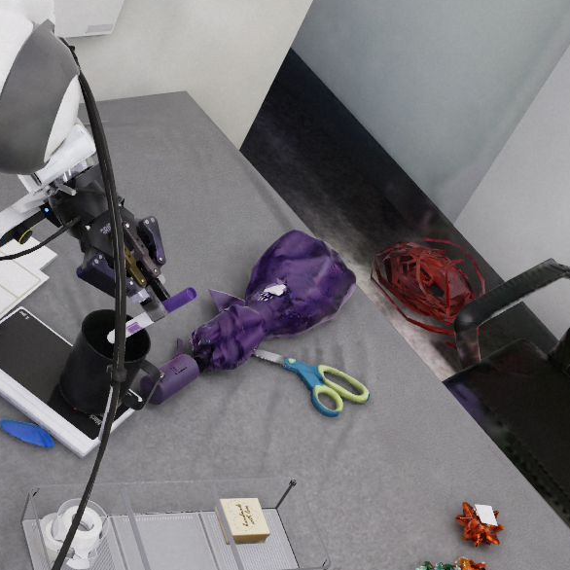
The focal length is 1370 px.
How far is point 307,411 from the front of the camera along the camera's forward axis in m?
1.792

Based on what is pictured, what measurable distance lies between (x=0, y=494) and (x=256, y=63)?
3.298 ft

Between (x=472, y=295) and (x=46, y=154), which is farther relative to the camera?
(x=472, y=295)

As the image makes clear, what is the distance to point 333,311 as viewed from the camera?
6.294 feet

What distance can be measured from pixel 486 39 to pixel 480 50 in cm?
3.0

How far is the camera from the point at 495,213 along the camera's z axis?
10.886 ft

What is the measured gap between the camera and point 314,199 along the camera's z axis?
3421 mm

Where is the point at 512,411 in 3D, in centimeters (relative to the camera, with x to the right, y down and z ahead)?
(40.1, 22.4, 240.0)

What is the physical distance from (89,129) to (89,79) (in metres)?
0.075

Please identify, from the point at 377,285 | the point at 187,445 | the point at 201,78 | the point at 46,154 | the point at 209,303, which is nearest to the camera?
the point at 46,154

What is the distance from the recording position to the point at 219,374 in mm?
1774

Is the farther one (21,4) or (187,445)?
(187,445)

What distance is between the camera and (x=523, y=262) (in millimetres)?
3285

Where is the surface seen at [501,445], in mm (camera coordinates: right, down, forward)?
(369, 273, 2319)

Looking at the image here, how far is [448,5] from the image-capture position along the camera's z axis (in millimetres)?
3301

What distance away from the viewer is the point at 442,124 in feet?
11.106

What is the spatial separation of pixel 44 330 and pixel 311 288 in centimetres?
38.5
